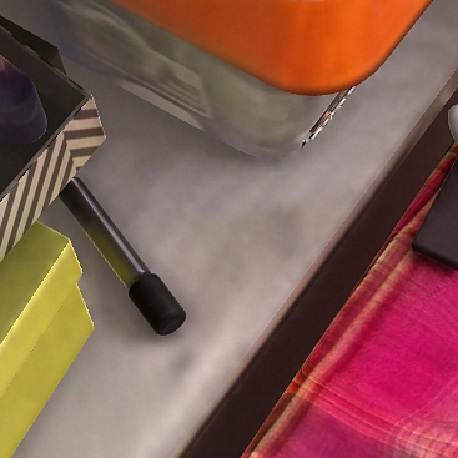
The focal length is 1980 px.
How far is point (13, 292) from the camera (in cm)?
81.4
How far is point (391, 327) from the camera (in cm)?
91.2
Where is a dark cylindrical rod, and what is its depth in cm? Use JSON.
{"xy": [101, 238], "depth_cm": 91.8}
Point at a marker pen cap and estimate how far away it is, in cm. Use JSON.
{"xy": [161, 307], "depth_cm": 90.0}
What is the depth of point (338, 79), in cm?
79.3
